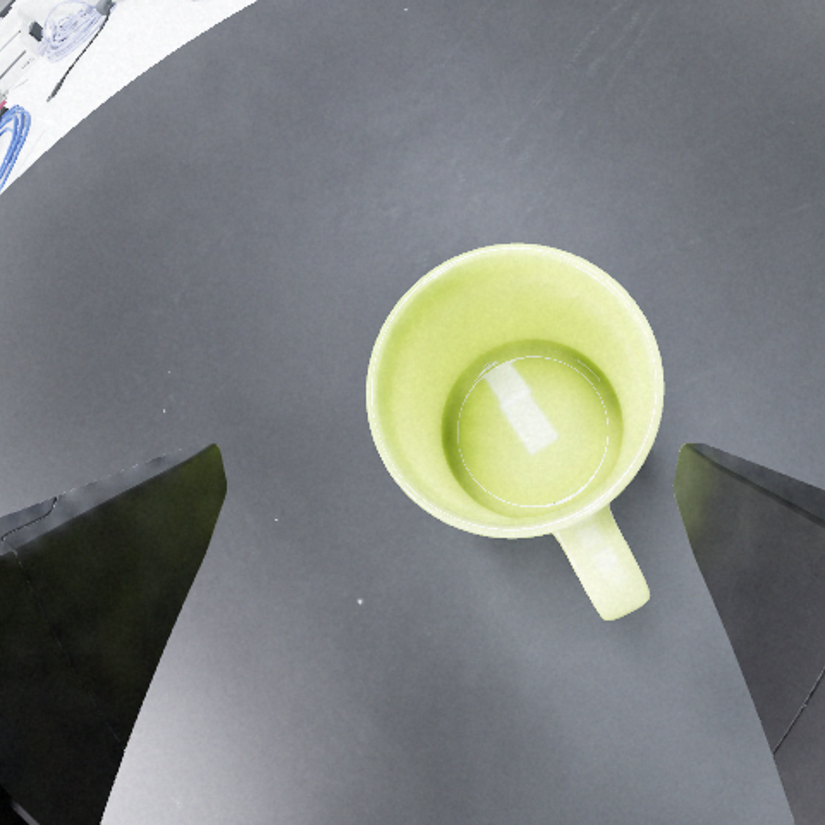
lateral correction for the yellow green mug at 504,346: right
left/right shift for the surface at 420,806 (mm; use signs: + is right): -17
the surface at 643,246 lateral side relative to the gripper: right
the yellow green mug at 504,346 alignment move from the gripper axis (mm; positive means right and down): (22, 16)
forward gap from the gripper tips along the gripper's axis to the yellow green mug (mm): 145
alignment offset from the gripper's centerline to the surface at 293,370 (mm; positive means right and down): (-84, 36)
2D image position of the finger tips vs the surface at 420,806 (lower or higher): higher
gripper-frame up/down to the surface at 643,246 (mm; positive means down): -29
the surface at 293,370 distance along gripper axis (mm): 176
